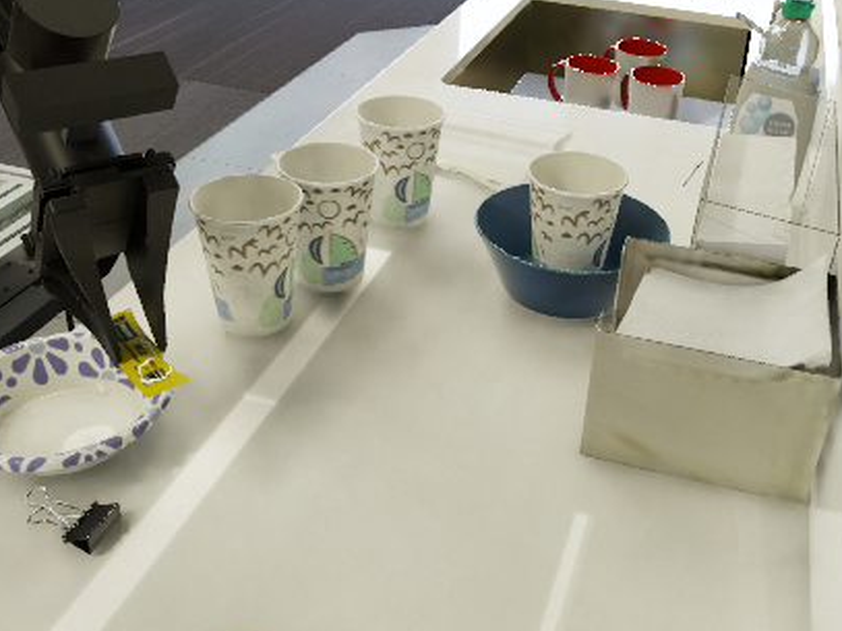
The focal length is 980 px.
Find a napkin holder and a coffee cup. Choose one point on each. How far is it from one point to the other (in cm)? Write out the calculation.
Napkin holder: pixel (692, 406), depth: about 66.5 cm
Coffee cup: pixel (253, 224), depth: about 74.2 cm
Offset in the image plane: about 34.2 cm
Depth offset = 74.2 - 66.5 = 7.7 cm
Straight-line distance = sqrt(offset in the image plane^2 + depth offset^2) = sqrt(34.2^2 + 7.7^2) = 35.1 cm
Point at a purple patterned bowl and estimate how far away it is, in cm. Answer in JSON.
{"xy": [38, 404], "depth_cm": 71.8}
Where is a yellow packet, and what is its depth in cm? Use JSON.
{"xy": [164, 375], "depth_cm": 62.7}
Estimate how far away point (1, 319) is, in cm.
98.7
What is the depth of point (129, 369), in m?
0.628
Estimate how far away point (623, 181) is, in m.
0.857
